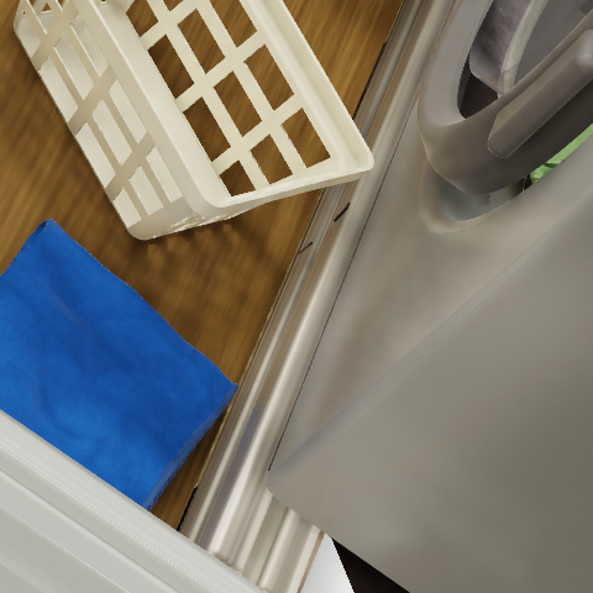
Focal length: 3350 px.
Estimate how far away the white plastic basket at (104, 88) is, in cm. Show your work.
Real size ≈ 10.2 cm
Opposite edges: (81, 150), (298, 27)
Size in pixels = √((298 - 81)² + (150 - 27)²) = 249 px
Depth = focal length · real size / size in pixels = 3350 · 10.2 / 249 = 137.2 cm
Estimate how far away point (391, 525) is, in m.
1.235
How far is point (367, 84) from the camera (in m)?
1.484
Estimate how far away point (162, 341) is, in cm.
128.4
